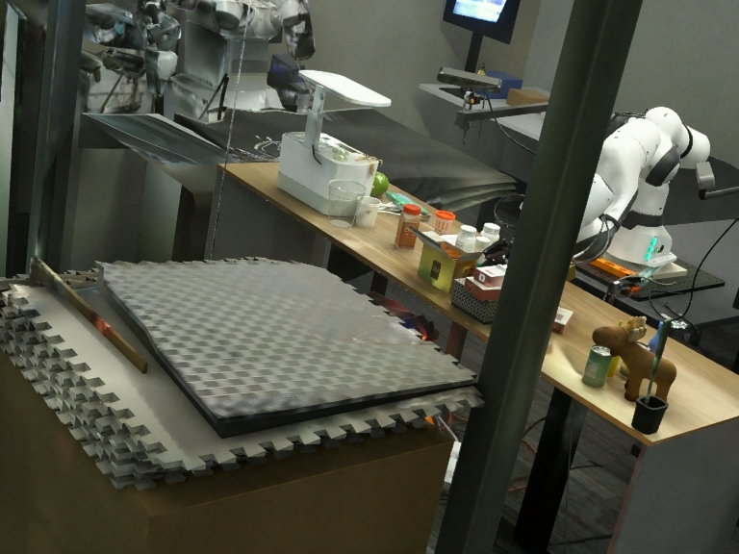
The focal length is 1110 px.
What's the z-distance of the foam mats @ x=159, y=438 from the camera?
Approximately 1.79 m.
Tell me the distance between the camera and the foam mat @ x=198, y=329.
Approximately 2.07 m.
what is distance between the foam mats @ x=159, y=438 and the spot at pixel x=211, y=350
Approximately 0.25 m.
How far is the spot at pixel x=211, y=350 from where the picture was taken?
Approximately 2.00 m.
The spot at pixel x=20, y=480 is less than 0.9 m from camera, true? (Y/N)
N.
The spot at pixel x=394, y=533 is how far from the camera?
Approximately 2.24 m.
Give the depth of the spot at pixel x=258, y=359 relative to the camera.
Approximately 2.01 m.
